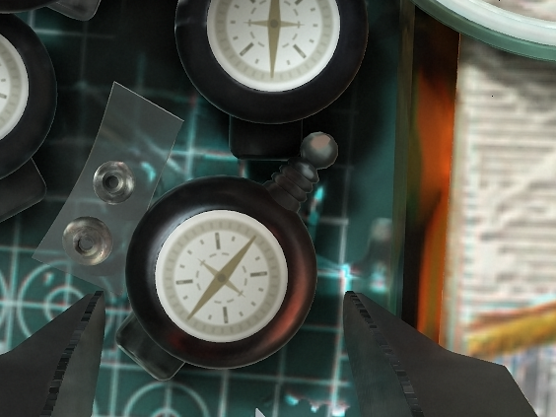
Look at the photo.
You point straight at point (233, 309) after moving 0.2 cm to the right and 0.3 cm down.
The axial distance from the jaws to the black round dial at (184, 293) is 0.6 cm.
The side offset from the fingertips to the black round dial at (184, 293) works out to 0.6 cm to the left.
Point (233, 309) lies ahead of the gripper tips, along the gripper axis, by 0.5 cm.
